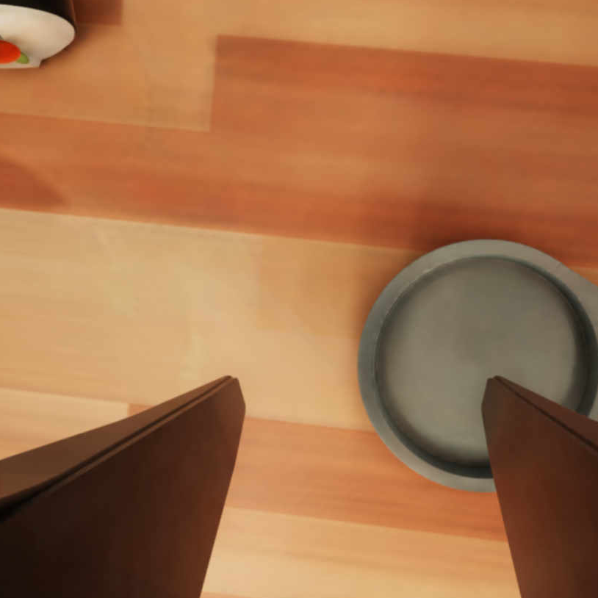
How much do the fingers need to go left or right to get in line with pixel x=67, y=26? Measure in metres. Answer: left: 0.084
Looking at the image, how far left or right of the fingertips is pixel x=408, y=162? Measure in metres. Answer: right: 0.013
Approach-axis distance from fingertips to pixel x=408, y=162, please. Measure in metres. Just the number. Answer: 0.079
camera to pixel x=67, y=26 distance pls
Measure in metres. Just the number. Answer: 0.155
